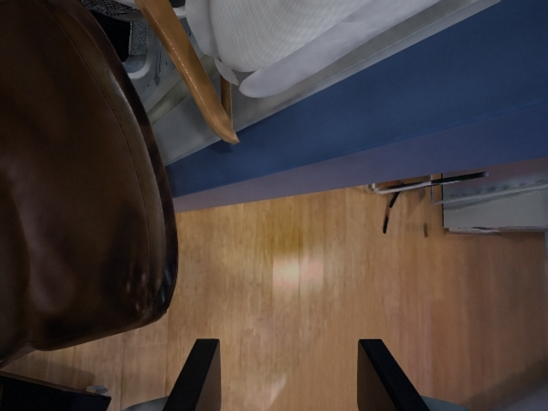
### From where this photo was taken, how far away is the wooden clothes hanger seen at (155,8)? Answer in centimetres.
31.1 centimetres

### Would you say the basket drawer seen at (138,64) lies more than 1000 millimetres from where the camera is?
no

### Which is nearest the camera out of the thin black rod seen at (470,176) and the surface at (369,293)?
the thin black rod seen at (470,176)

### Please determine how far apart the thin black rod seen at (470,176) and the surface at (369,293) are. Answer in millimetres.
715 millimetres

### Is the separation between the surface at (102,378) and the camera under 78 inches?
yes

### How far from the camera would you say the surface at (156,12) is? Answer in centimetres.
31.1 centimetres

